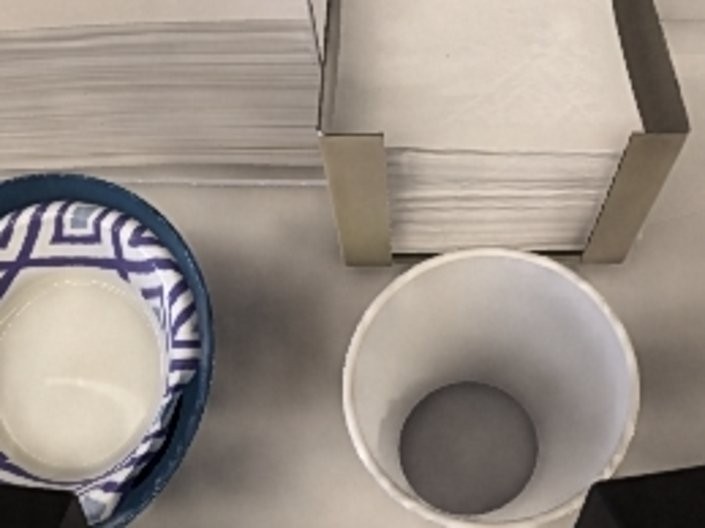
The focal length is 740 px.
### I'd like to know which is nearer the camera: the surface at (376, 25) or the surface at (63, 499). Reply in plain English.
Looking at the surface at (376, 25) and the surface at (63, 499), the camera sits closer to the surface at (63, 499).

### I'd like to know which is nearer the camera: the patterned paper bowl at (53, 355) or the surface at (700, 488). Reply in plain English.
Looking at the patterned paper bowl at (53, 355) and the surface at (700, 488), the camera sits closer to the surface at (700, 488).

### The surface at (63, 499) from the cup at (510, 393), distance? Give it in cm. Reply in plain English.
The 3D distance between the surface at (63, 499) and the cup at (510, 393) comes to 28.7cm.

